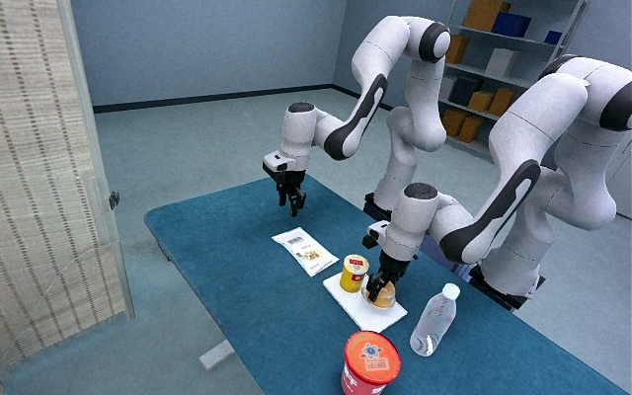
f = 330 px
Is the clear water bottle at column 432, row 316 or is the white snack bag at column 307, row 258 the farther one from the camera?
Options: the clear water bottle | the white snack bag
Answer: the white snack bag
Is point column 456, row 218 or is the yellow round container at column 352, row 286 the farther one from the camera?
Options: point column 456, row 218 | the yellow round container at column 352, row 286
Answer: the yellow round container at column 352, row 286
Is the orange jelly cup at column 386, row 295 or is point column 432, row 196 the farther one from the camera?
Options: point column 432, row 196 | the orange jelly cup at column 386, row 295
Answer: the orange jelly cup at column 386, row 295
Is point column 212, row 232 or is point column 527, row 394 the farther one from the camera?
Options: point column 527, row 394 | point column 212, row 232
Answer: point column 212, row 232
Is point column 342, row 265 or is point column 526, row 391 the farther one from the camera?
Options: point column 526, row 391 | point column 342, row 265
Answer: point column 342, row 265
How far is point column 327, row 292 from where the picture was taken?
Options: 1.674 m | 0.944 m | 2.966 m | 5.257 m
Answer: 0.944 m
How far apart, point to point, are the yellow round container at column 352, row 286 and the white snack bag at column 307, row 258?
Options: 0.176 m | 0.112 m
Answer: 0.176 m
